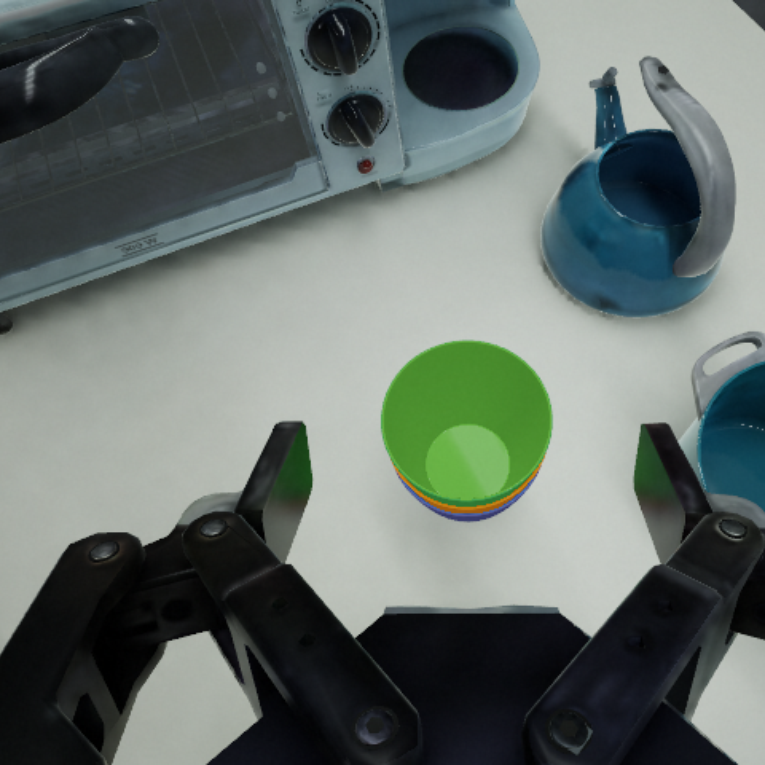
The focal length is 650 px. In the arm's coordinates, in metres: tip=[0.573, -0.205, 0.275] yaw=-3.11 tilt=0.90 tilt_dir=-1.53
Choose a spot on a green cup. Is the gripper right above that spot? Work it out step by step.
Green cup: at (491, 437)
Going straight down, the gripper lands at: (471, 547)
Offset right in the picture: about 0.012 m
Offset up in the picture: about 0.056 m
Picture right, in the arm's axes = (cos(yaw), sin(yaw)) = (cos(-3.11), sin(-3.11)) = (-1.000, -0.032)
Picture up, in the arm's axes = (-sin(yaw), cos(yaw)) = (0.032, -1.000)
Move = offset right * picture right + offset up * picture up = 0.012 * (-1.000, -0.032) + 0.056 * (0.032, -1.000) = (-0.010, -0.056) m
Target = tip + move = (0.573, -0.205) + (-0.010, -0.056) = (0.563, -0.261) m
Length of the move = sqrt((-0.010)^2 + (-0.056)^2) = 0.057 m
Lined up (within 0.02 m)? 0.057 >= 0.02, so no
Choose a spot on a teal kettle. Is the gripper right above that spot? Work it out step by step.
Teal kettle: at (660, 209)
Going straight down, the gripper lands at: (471, 547)
Offset right in the picture: about 0.140 m
Offset up in the picture: about 0.241 m
Picture right, in the arm's axes = (cos(yaw), sin(yaw)) = (cos(-3.11), sin(-3.11)) = (-1.000, -0.032)
Picture up, in the arm's axes = (-sin(yaw), cos(yaw)) = (0.032, -1.000)
Move = offset right * picture right + offset up * picture up = 0.140 * (-1.000, -0.032) + 0.241 * (0.032, -1.000) = (-0.132, -0.245) m
Target = tip + move = (0.573, -0.205) + (-0.132, -0.245) = (0.441, -0.450) m
Length of the move = sqrt((-0.132)^2 + (-0.245)^2) = 0.278 m
Lined up (within 0.02 m)? 0.278 >= 0.02, so no
